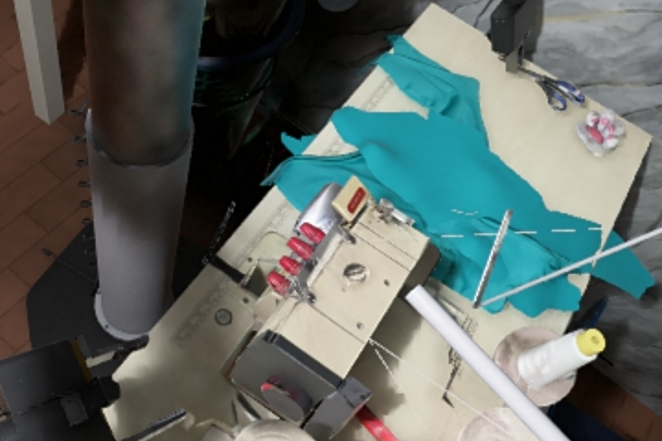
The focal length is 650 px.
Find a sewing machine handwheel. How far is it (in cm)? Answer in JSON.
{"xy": [300, 405], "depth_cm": 82.5}
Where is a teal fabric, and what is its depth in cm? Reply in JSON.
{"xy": [401, 160], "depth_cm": 119.0}
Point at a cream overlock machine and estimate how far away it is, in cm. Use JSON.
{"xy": [324, 320], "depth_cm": 80.3}
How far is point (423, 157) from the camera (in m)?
1.213
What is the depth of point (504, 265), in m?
1.119
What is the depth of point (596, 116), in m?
1.318
